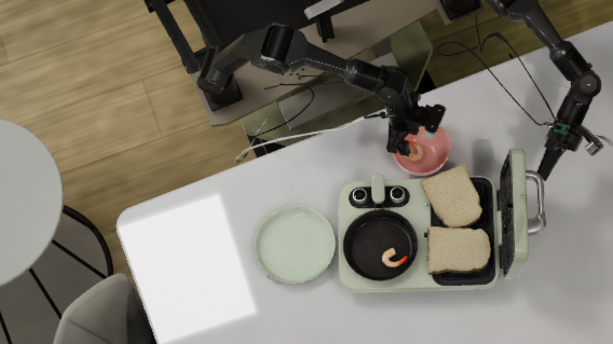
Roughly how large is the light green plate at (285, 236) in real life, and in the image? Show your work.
Actual size ~ 18.0 cm
Edge pixels: (259, 262), (331, 226)
Size in the image = sqrt((331 - 259)**2 + (262 - 226)**2) = 80 px
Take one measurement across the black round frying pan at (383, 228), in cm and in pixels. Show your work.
Actual size ~ 14.9 cm
Edge pixels: (356, 218), (417, 246)
Size in the image = sqrt((417 - 356)**2 + (246 - 218)**2) = 67 px
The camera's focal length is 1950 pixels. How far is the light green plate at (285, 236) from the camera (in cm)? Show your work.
Distance from the camera = focal length * actual size / size in the image = 1950 * 18.0 / 80 = 438.8 cm
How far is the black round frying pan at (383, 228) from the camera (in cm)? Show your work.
Distance from the camera = focal length * actual size / size in the image = 1950 * 14.9 / 67 = 433.7 cm
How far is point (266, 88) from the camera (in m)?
4.517
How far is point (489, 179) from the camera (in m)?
4.304
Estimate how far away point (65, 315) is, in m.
4.212
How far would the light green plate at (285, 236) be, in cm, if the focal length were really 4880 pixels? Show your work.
Distance from the camera = focal length * actual size / size in the image = 4880 * 18.0 / 80 = 1098.0 cm
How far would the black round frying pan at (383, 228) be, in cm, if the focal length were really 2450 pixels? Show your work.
Distance from the camera = focal length * actual size / size in the image = 2450 * 14.9 / 67 = 544.9 cm
